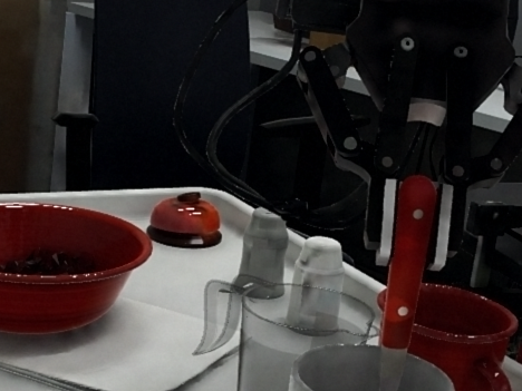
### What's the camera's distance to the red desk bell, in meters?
0.939 metres

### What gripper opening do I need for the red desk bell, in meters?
0.065 metres

